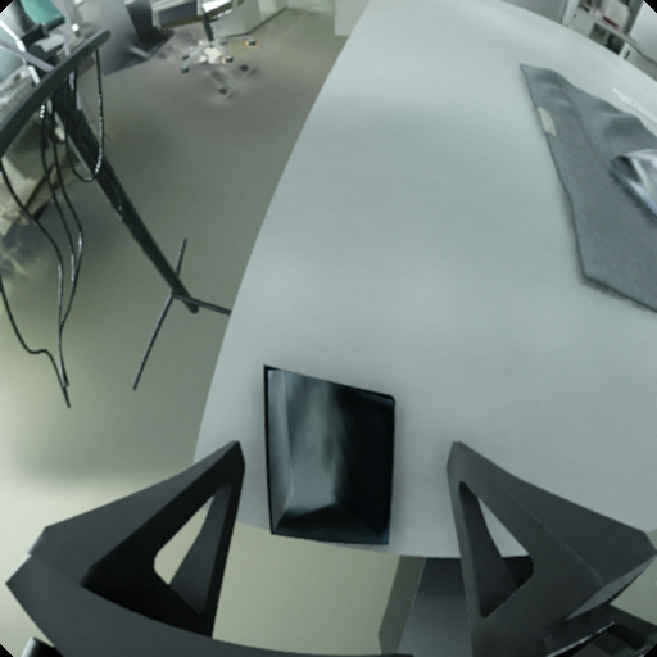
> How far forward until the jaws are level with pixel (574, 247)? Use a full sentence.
The fingertips would come level with pixel (574, 247) after a forward move of 85 mm.
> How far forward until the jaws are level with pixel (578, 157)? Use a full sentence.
The fingertips would come level with pixel (578, 157) after a forward move of 142 mm.
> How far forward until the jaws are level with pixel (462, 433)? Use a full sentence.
The fingertips would come level with pixel (462, 433) after a forward move of 18 mm.
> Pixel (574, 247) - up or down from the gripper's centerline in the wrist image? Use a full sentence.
In the wrist camera image, pointing straight at pixel (574, 247) requires the gripper to move up.
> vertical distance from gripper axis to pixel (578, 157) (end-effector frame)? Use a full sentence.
The vertical component of pixel (578, 157)'s offset from the gripper axis, in the wrist image, is 150 mm up.
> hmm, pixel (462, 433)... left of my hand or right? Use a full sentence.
Relative to the gripper, pixel (462, 433) is on the right.
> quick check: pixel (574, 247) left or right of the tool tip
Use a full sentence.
Relative to my fingers, pixel (574, 247) is on my right.
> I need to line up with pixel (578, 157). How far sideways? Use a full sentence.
To line the gripper up with pixel (578, 157), it needs to move 194 mm right.
